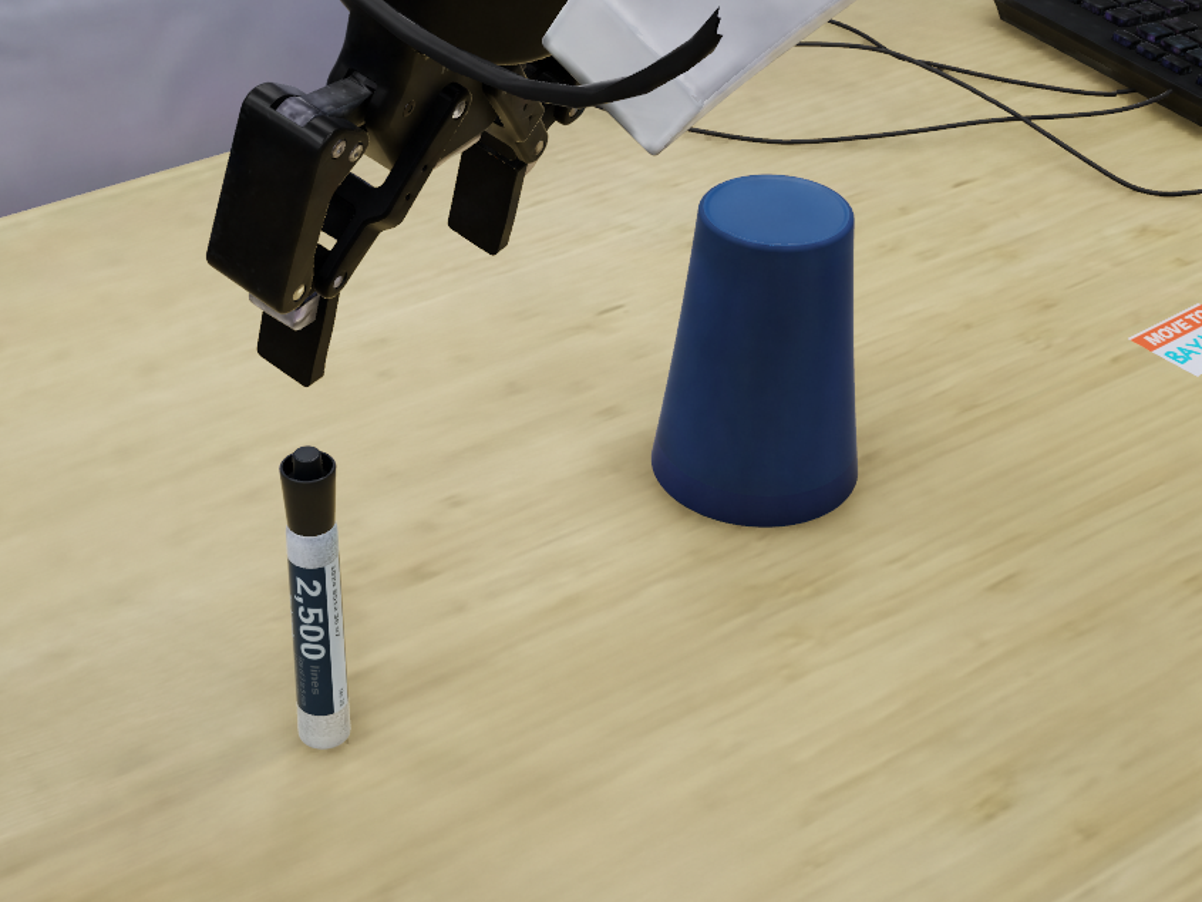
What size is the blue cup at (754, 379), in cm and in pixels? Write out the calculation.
Real size: about 13.9 cm
Edge pixels: (754, 175), (754, 526)
Apparent size = 526 - 175 = 351 px
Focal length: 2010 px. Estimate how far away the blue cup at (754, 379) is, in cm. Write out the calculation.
Distance = focal length * real size / apparent size = 2010 * 13.9 / 351 = 79.6 cm
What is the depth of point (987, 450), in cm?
84.8
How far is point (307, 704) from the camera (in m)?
0.689
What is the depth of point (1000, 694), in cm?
72.2
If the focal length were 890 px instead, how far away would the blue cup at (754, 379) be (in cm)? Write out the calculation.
Distance = focal length * real size / apparent size = 890 * 13.9 / 351 = 35.2 cm
